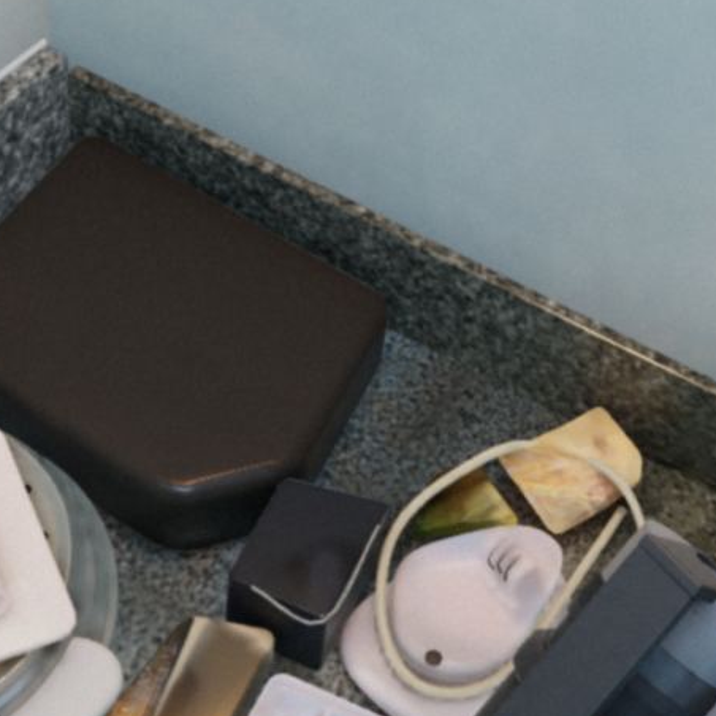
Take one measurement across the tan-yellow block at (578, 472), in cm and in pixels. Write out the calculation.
Real size ≈ 6.5 cm
Endpoints: (554, 429), (600, 511)
Size in the image = sqrt((600 - 554)^2 + (511 - 429)^2) = 94 px
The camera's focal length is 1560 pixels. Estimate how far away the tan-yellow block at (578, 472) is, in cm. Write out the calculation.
Distance = focal length * real size / size in the image = 1560 * 6.5 / 94 = 107.9 cm
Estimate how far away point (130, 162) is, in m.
1.185
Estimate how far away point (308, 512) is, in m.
0.992
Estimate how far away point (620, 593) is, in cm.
61.5
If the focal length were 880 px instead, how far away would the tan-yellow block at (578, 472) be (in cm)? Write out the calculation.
Distance = focal length * real size / size in the image = 880 * 6.5 / 94 = 60.9 cm
